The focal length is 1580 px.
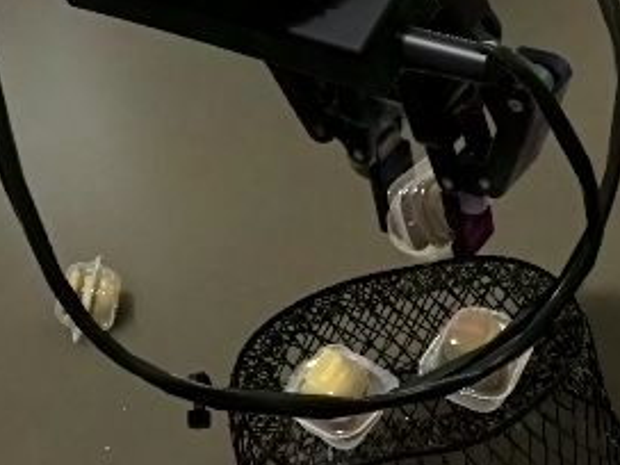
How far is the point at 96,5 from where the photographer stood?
0.534m

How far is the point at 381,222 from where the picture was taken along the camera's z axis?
66.5 centimetres

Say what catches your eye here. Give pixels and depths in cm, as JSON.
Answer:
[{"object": "small plastic package", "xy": [422, 231], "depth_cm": 63.9}, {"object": "black wire basket", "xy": [580, 317], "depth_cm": 65.6}]

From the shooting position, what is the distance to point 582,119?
930mm

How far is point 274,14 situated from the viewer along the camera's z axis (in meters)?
0.480

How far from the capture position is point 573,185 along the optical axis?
0.888m

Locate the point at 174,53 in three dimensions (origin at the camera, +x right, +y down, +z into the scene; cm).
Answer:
(-8.8, -11.8, 107.3)

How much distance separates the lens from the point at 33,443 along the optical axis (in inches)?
32.61

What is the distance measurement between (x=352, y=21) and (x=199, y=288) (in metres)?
0.441

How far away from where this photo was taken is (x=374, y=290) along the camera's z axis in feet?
2.306

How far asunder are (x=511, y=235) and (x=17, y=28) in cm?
43.5

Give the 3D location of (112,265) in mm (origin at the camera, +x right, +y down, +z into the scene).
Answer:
(-111, 19, 922)

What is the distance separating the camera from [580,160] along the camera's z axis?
46.4 centimetres

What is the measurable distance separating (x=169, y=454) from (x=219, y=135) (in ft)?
0.847
